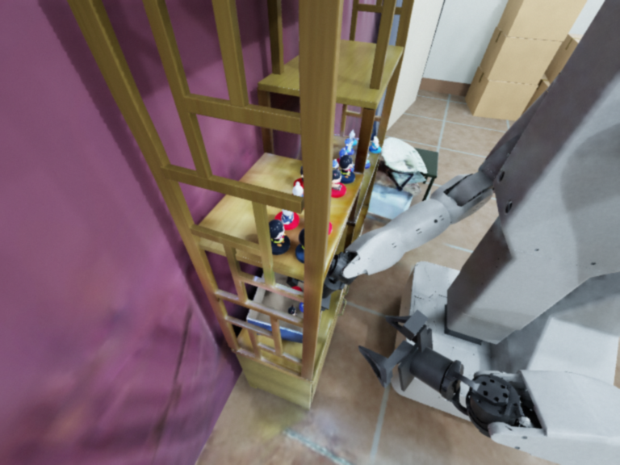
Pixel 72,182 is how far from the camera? 0.313m
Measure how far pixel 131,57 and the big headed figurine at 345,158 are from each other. 0.372m
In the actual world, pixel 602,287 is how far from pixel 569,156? 0.472m
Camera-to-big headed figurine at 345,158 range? 0.558m
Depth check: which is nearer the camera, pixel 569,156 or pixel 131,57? pixel 131,57
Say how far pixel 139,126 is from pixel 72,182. 0.099m
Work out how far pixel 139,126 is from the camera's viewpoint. 0.317m
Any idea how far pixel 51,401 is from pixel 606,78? 0.858m
